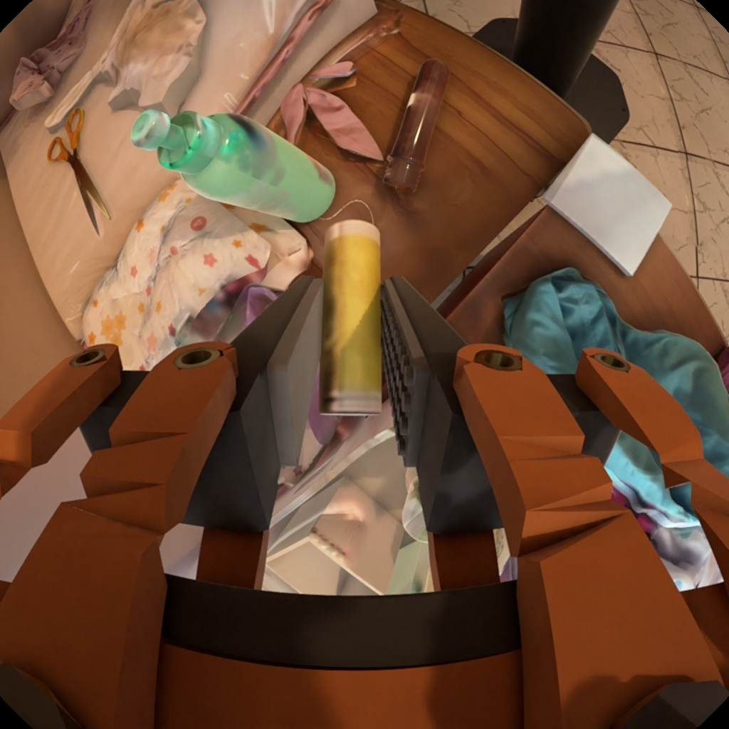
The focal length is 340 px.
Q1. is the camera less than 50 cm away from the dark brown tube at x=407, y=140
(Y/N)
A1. Y

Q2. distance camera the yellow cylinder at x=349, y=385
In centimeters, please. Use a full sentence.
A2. In this image, the depth of the yellow cylinder at x=349, y=385 is roughly 9.3 cm.

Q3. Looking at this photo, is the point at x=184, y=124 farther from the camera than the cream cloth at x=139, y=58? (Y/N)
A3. N

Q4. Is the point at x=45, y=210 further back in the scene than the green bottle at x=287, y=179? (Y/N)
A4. Y

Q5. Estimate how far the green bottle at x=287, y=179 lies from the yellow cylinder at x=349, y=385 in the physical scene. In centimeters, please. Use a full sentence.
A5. The distance from the yellow cylinder at x=349, y=385 to the green bottle at x=287, y=179 is 17.1 cm.

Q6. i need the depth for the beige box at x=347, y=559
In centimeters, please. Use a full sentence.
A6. The depth of the beige box at x=347, y=559 is 23.1 cm.

